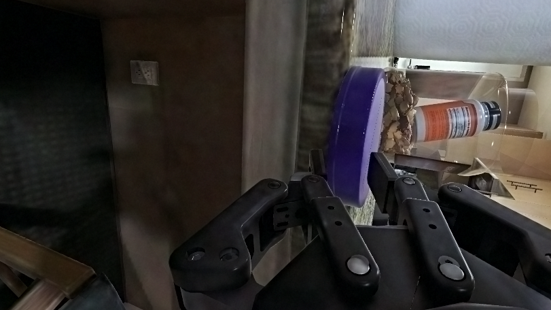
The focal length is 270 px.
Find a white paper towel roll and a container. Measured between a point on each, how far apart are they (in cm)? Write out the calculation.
White paper towel roll: pixel (452, 1), depth ~ 39.9 cm
Container: pixel (448, 104), depth ~ 30.5 cm
Offset across the image ~ 17.7 cm
Depth offset = 39.9 - 30.5 = 9.4 cm
Straight-line distance = sqrt(offset across the image**2 + depth offset**2) = sqrt(17.7**2 + 9.4**2) = 20.0 cm
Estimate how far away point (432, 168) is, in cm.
37.1
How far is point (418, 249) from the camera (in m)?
0.084
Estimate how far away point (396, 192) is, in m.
0.123
